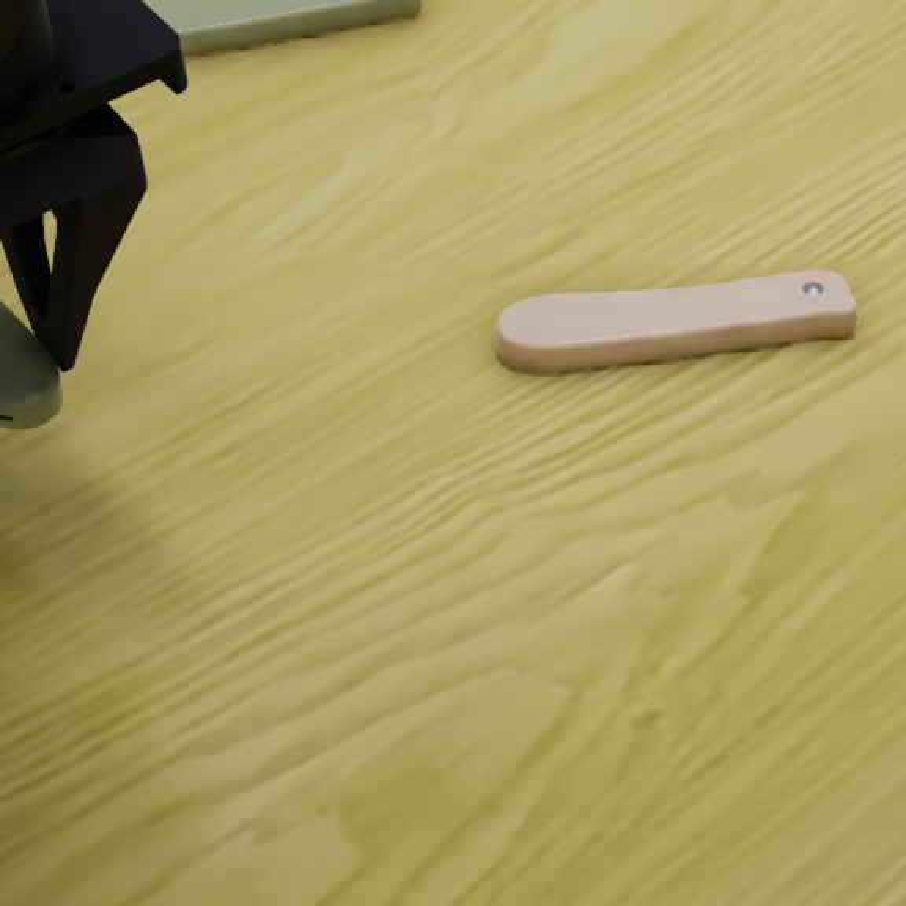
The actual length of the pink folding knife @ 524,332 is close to 0.101 metres.
